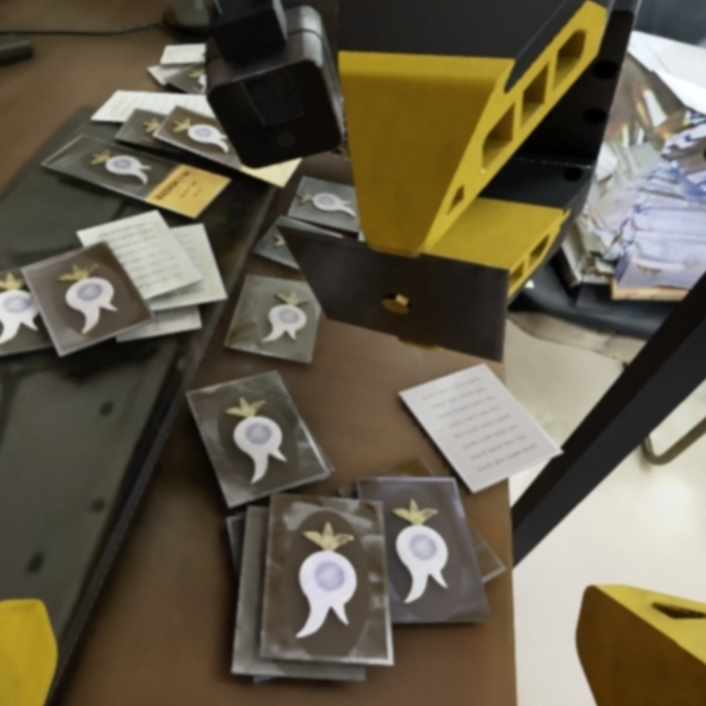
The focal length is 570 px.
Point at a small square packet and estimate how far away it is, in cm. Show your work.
Location: (74, 315)
Opposite edges: (39, 313), (130, 278)
Span in pixels = sqrt((130 - 39)**2 + (313 - 278)**2) = 97 px
True span ~ 3.9 cm
Depth = focal length * true span / span in pixels = 570 * 3.9 / 97 = 22.9 cm
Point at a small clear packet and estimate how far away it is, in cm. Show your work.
Location: (238, 434)
Opposite edges: (207, 453), (300, 417)
Span in pixels = sqrt((300 - 207)**2 + (453 - 417)**2) = 100 px
True span ~ 4.2 cm
Depth = focal length * true span / span in pixels = 570 * 4.2 / 100 = 23.9 cm
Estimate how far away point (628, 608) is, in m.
0.078
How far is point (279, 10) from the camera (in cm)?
17.5
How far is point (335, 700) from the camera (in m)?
0.184
